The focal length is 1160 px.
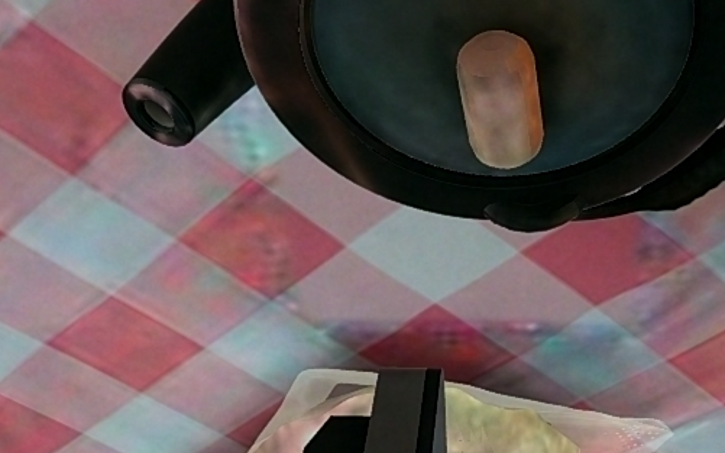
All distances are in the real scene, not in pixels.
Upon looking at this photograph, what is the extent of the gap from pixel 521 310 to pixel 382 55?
0.501 feet

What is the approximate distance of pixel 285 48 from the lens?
184 millimetres

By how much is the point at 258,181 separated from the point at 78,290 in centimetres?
6.8

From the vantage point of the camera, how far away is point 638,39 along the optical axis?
0.571ft

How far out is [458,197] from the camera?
0.671 ft

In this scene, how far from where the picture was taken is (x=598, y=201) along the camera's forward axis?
0.666 feet

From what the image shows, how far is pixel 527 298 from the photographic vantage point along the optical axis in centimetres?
31.5

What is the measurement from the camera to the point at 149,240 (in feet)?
1.017

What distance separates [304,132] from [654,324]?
0.159 metres

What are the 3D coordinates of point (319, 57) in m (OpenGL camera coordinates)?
(-0.007, 0.026, -0.184)

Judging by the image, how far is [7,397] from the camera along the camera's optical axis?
0.364 m

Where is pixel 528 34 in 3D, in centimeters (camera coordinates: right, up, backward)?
(2.5, 2.9, -17.4)

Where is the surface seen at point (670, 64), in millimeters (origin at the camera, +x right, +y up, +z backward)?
(48, 25, -178)

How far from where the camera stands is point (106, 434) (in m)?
0.376

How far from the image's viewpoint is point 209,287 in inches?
12.65

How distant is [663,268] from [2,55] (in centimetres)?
16.9

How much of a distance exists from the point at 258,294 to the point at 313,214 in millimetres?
36

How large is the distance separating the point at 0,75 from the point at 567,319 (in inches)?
6.17
